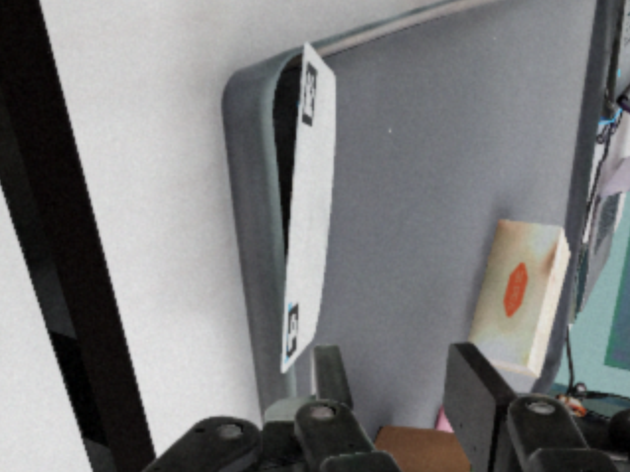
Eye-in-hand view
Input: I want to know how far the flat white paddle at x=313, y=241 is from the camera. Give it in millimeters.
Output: I'd say 270 mm.
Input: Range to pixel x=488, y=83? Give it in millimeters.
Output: 518 mm, roughly.
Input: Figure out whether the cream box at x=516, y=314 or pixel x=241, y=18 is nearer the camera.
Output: The nearer one is pixel x=241, y=18.
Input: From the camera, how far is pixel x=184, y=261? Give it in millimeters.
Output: Around 231 mm.
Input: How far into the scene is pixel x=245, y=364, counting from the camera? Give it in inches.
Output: Depth: 11 in.
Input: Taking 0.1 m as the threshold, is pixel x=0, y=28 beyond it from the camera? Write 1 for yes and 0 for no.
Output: 1
